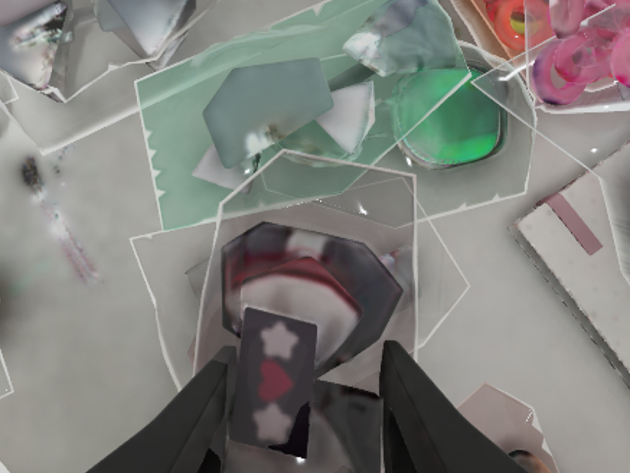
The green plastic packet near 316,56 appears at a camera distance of 15.8 cm.
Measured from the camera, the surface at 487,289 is 19.4 cm away.
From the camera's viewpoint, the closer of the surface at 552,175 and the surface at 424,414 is the surface at 424,414.
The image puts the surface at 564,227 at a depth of 18.6 cm.
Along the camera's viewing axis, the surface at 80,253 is 19.6 cm out.
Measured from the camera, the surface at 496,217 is 19.8 cm away.
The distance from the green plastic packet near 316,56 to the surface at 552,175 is 11.5 cm.
